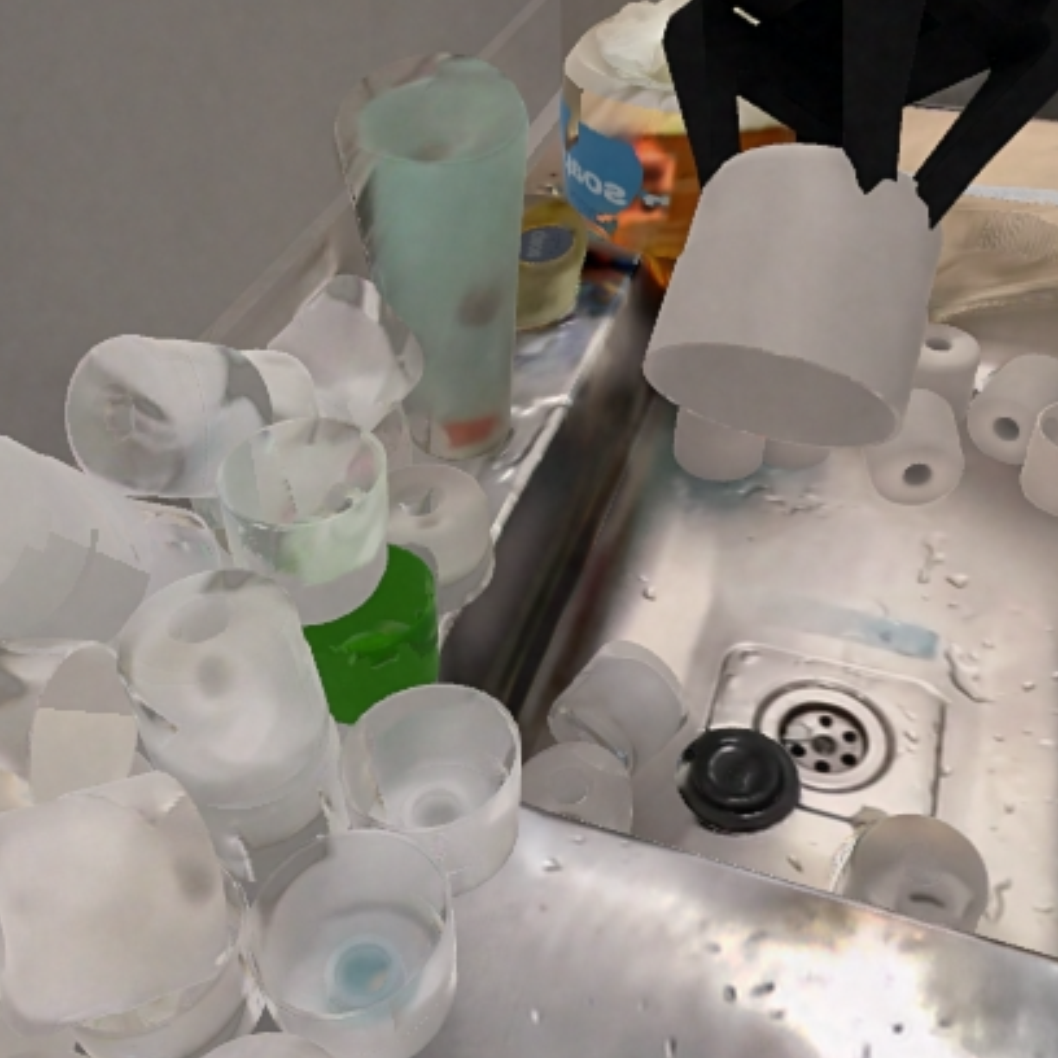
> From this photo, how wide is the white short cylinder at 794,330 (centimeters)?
roughly 5.7 cm
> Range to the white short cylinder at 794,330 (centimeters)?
roughly 22.9 cm
